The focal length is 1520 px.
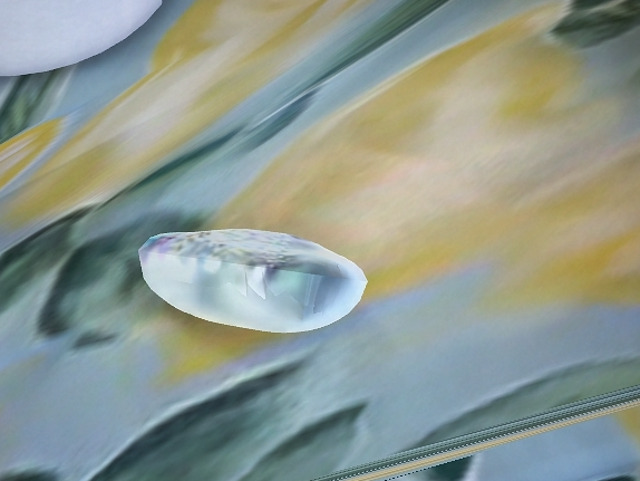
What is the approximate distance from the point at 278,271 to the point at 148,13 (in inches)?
4.86

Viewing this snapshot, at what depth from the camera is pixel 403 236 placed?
415 mm

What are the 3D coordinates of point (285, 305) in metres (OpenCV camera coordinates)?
(-0.008, 0.015, 0.344)

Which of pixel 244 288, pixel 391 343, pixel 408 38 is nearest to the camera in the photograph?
pixel 244 288

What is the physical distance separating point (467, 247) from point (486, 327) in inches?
0.97

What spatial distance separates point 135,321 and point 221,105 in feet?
0.24

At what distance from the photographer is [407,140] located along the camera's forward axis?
43.2 centimetres

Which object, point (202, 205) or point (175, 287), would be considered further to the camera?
point (202, 205)

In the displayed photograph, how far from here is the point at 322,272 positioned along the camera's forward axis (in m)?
0.34

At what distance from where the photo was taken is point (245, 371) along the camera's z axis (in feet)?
1.27

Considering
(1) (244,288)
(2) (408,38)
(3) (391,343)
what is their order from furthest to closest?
1. (2) (408,38)
2. (3) (391,343)
3. (1) (244,288)

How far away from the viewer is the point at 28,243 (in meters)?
0.40

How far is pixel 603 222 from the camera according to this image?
42.7 cm

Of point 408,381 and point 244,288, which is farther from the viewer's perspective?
point 408,381

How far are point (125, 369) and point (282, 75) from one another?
0.340ft

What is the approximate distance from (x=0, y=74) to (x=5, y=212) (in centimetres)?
4.4

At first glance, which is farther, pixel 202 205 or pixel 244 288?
pixel 202 205

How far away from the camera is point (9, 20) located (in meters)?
0.40

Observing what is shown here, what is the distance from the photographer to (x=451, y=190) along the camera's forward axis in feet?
1.39

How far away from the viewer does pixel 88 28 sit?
0.42m

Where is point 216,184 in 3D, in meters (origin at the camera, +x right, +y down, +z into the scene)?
(-0.028, -0.015, 0.415)

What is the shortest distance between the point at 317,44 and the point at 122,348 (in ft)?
0.38

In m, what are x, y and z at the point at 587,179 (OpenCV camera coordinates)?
(0.076, -0.017, 0.434)
